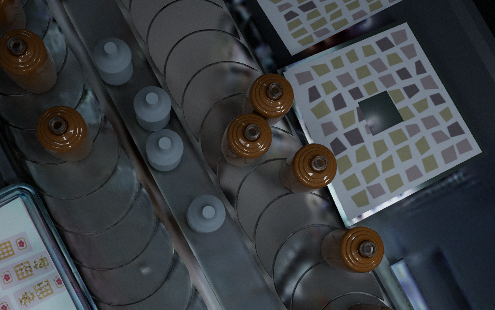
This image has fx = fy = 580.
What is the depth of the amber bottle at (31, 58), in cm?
101.8
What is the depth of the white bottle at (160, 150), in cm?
103.8
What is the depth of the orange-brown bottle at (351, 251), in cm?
104.9
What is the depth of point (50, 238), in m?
1.093
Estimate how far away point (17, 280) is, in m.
1.060
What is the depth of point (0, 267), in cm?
105.9
